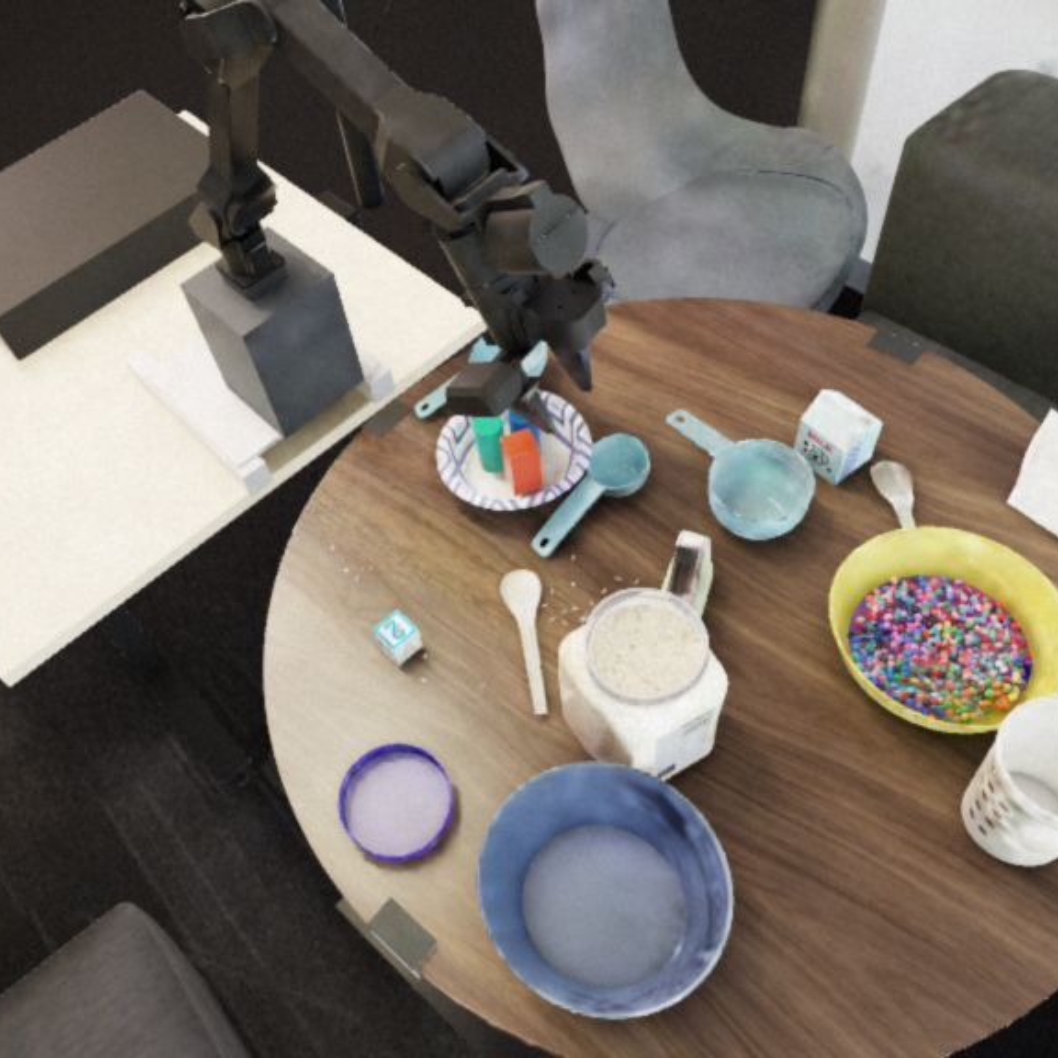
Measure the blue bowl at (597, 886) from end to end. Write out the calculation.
Actual size ~ 17.2 cm
Edges: (604, 762), (604, 1017)
Apparent size = 1017 - 762 = 255 px
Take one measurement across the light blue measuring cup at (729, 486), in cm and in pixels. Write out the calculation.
Actual size ~ 7.9 cm
Edges: (718, 519), (745, 440)
Apparent size = sqrt((745 - 718)**2 + (519 - 440)**2) = 83 px
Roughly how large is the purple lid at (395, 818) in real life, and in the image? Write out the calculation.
Actual size ~ 9.8 cm
Edges: (395, 744), (395, 861)
Apparent size = 861 - 744 = 117 px
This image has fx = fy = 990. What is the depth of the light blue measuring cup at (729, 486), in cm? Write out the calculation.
Depth = focal length * actual size / apparent size = 990 * 7.9 / 83 = 94.2 cm
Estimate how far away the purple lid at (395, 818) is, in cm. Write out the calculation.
Depth = focal length * actual size / apparent size = 990 * 9.8 / 117 = 82.9 cm
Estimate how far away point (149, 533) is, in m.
1.338
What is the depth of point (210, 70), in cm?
87.9
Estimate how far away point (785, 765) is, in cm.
78.7
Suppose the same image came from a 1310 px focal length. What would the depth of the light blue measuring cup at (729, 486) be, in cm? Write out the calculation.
Depth = focal length * actual size / apparent size = 1310 * 7.9 / 83 = 124.7 cm
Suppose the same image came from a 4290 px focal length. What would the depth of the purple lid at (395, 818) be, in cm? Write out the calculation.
Depth = focal length * actual size / apparent size = 4290 * 9.8 / 117 = 359.3 cm
